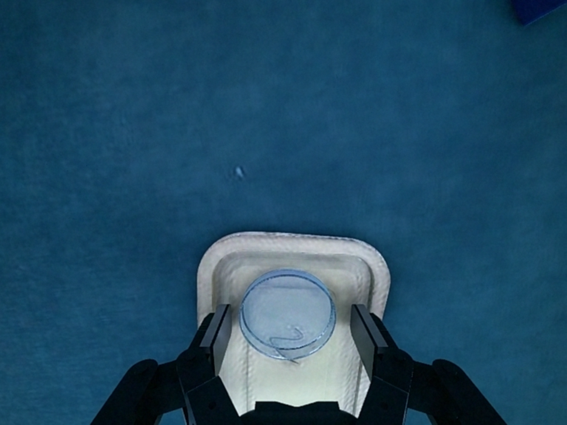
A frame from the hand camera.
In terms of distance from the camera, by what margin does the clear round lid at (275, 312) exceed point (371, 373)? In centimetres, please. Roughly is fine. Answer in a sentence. The range offset of the clear round lid at (275, 312) beyond point (371, 373) is 4 cm.
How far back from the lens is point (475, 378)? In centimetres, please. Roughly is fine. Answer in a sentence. In camera coordinates, point (475, 378) has a depth of 17 cm.
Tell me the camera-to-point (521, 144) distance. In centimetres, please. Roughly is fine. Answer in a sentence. Point (521, 144) has a depth from the camera of 13 cm.
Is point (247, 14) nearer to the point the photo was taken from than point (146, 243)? Yes
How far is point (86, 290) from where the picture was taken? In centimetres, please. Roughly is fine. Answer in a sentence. Point (86, 290) has a depth from the camera of 16 cm.
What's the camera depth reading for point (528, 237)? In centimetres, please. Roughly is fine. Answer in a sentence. Relative to the camera, point (528, 237) sits at a depth of 15 cm.
